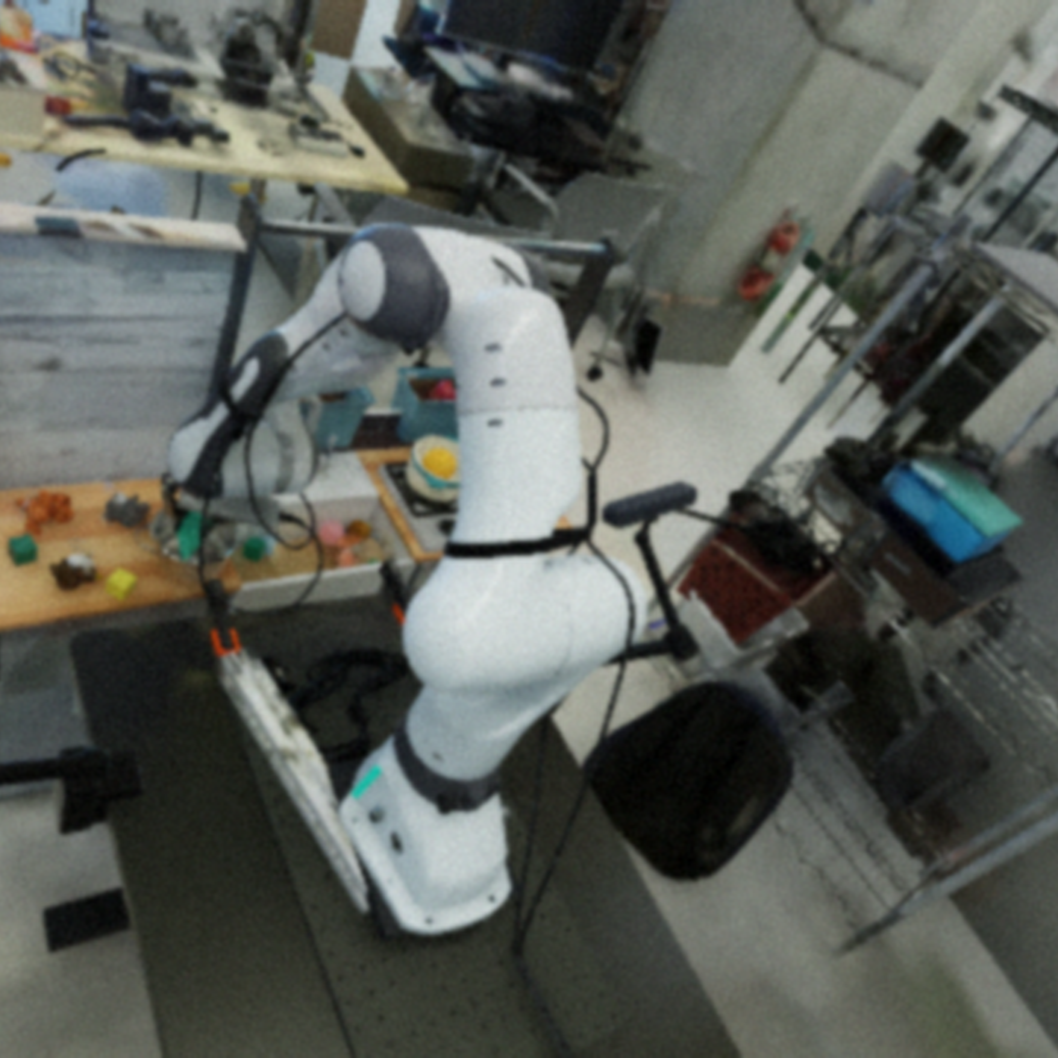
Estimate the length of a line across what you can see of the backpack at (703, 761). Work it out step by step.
Actual size ≈ 44.6 cm
Edge pixels: (626, 840), (763, 702)
Apparent size = sqrt((763 - 626)^2 + (840 - 702)^2) = 194 px
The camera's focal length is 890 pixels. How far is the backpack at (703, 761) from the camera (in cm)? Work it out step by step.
Depth = focal length * actual size / apparent size = 890 * 44.6 / 194 = 204.6 cm
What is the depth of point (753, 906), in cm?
206.4
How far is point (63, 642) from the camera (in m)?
1.296
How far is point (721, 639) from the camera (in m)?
2.302
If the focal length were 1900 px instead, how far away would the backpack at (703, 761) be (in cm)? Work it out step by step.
Depth = focal length * actual size / apparent size = 1900 * 44.6 / 194 = 436.8 cm
